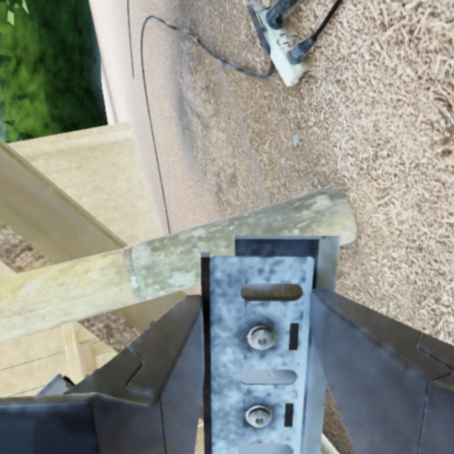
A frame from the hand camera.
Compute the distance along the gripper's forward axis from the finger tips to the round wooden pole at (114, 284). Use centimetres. 35 centimetres along the approach axis.
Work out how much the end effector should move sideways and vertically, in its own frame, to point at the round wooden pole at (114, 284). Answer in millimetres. It's 122 millimetres to the left and 156 millimetres down.
